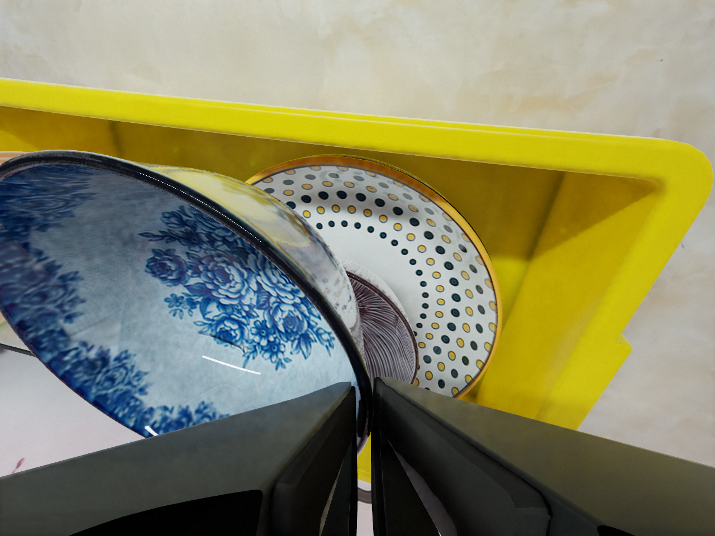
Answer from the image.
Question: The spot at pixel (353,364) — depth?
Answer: 6.4 centimetres

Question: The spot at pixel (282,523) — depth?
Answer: 1.5 centimetres

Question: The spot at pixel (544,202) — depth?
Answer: 19.5 centimetres

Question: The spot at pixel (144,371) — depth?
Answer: 12.3 centimetres

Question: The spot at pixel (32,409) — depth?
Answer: 45.4 centimetres

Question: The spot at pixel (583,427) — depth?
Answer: 27.5 centimetres

